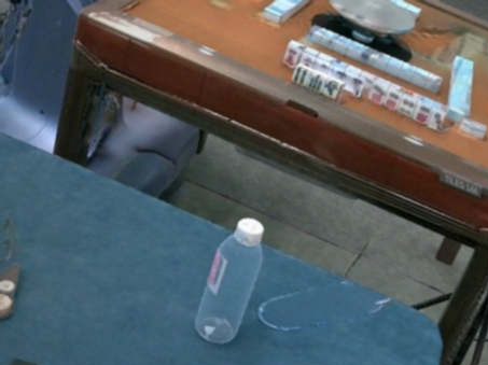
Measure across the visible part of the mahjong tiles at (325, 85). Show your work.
Actual size: about 10.4 cm
Edge pixels: (294, 72), (342, 93)
Size in pixels = sqrt((342 - 294)^2 + (93 - 72)^2) = 52 px
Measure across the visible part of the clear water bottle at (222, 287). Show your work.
Actual size: about 5.4 cm
Edge pixels: (206, 282), (249, 296)
Size in pixels = sqrt((249 - 206)^2 + (296 - 282)^2) = 45 px
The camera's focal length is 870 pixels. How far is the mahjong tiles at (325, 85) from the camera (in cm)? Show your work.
Distance = focal length * actual size / size in pixels = 870 * 10.4 / 52 = 174.0 cm
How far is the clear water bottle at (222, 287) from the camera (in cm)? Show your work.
Distance = focal length * actual size / size in pixels = 870 * 5.4 / 45 = 104.4 cm
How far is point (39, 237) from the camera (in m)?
1.115
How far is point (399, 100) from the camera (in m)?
1.788
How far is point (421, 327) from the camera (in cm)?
121.5
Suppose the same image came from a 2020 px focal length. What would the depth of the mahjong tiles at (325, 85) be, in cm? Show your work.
Distance = focal length * actual size / size in pixels = 2020 * 10.4 / 52 = 404.0 cm
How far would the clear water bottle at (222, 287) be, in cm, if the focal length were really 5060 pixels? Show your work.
Distance = focal length * actual size / size in pixels = 5060 * 5.4 / 45 = 607.2 cm
